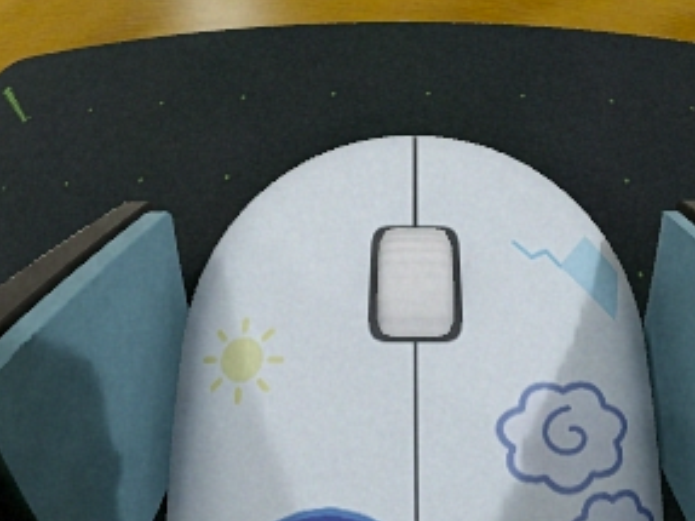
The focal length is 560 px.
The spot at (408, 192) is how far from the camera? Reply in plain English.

About 7.1 centimeters from the camera.

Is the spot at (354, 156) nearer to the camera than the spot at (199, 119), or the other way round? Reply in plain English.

Closer: the spot at (354, 156)

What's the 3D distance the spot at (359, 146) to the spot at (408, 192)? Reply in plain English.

Roughly 1.2 centimeters in a straight line.

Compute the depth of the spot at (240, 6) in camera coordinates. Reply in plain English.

The camera is 13.3 centimeters from the spot at (240, 6).

